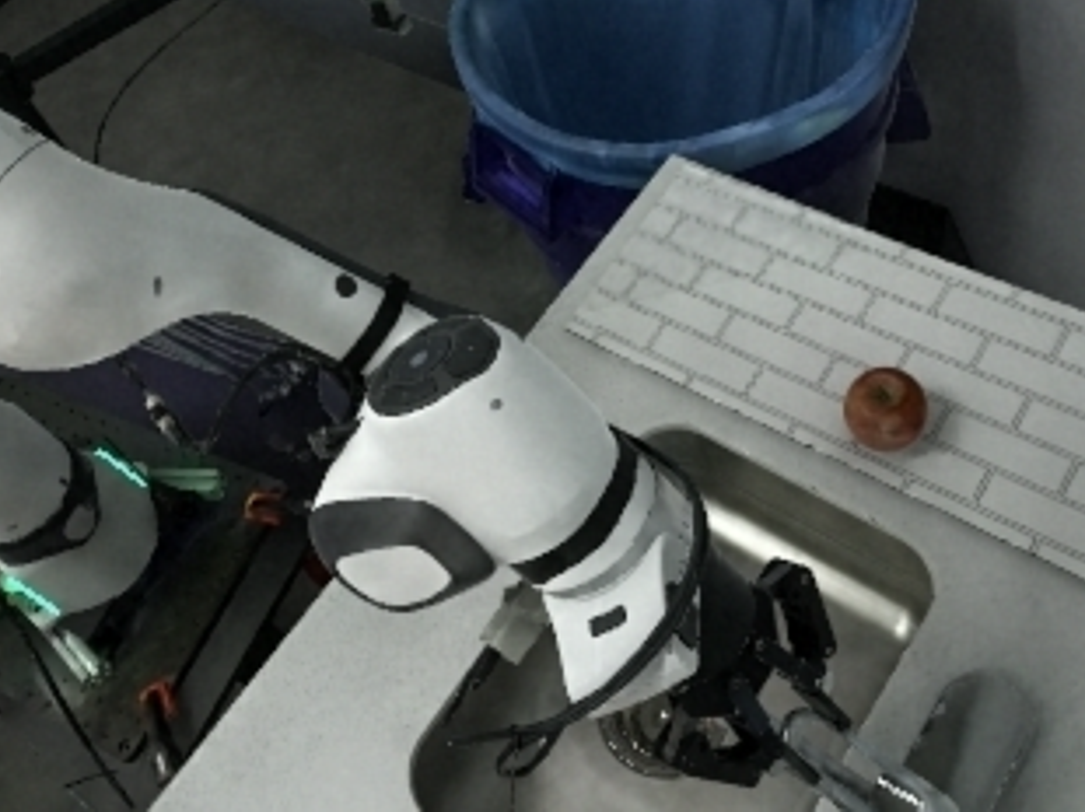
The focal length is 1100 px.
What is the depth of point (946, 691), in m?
0.77
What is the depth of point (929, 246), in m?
1.96
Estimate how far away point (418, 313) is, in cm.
63.9
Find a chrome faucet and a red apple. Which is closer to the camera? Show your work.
Chrome faucet: at (897, 785), depth ≈ 66.2 cm
Red apple: at (890, 404), depth ≈ 85.1 cm
Depths: 66.2 < 85.1
Answer: chrome faucet
